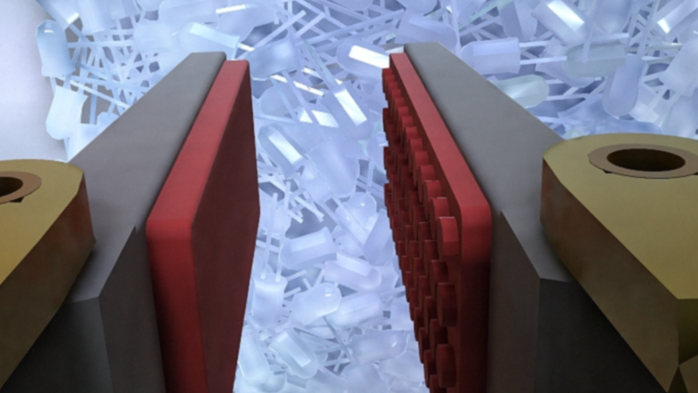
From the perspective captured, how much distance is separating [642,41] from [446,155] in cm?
7.3

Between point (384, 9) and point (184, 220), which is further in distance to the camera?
point (384, 9)

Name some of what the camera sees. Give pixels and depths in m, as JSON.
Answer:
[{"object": "loose led", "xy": [285, 47], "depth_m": 0.124}]

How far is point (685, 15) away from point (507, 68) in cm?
2.7

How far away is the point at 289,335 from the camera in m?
0.14

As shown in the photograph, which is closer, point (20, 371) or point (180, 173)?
point (20, 371)

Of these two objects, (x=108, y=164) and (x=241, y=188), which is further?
(x=241, y=188)

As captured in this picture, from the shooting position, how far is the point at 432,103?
0.08m

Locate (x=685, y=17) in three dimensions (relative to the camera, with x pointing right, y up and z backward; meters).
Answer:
(0.049, 0.026, -0.126)

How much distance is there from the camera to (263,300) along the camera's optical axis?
0.13 meters

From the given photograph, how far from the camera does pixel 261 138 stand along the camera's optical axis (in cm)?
12.8

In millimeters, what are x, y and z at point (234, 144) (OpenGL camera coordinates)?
(-12, 5, -85)

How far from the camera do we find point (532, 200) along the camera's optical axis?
5.4 cm

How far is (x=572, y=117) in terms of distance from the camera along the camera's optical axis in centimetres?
13.1

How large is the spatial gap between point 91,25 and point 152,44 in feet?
0.04

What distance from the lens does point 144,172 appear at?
62mm

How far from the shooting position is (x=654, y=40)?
0.13 metres

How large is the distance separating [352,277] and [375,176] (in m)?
0.02
